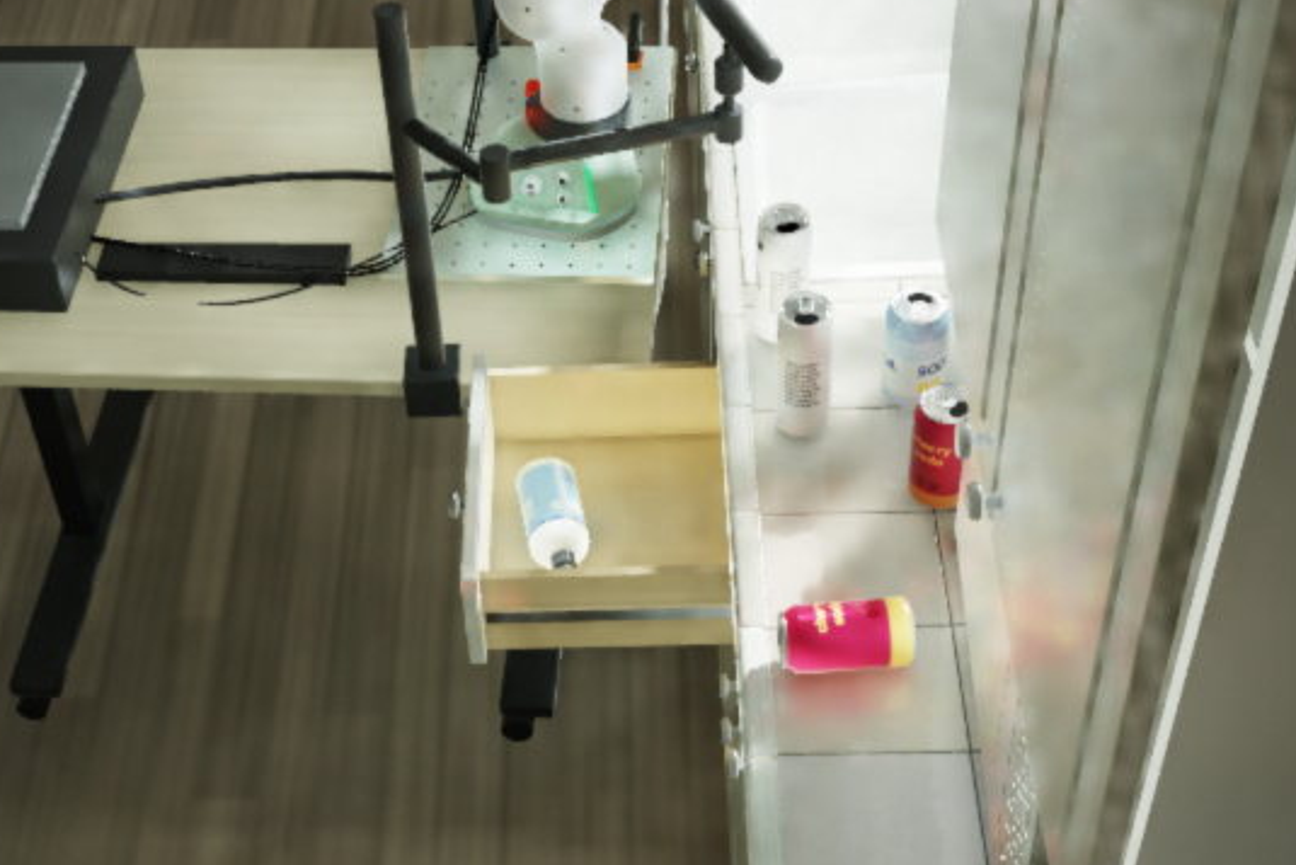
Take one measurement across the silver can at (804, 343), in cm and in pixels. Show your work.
True size ≈ 15.8 cm
Edge pixels: (804, 290), (804, 435)
Apparent size = 435 − 290 = 145 px
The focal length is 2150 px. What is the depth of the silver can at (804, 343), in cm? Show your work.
Depth = focal length × true size / apparent size = 2150 × 15.8 / 145 = 234.3 cm
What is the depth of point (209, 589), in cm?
347.7
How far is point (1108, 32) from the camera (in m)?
1.161
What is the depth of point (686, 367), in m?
2.478
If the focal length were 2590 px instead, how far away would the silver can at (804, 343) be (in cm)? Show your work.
Depth = focal length × true size / apparent size = 2590 × 15.8 / 145 = 282.2 cm
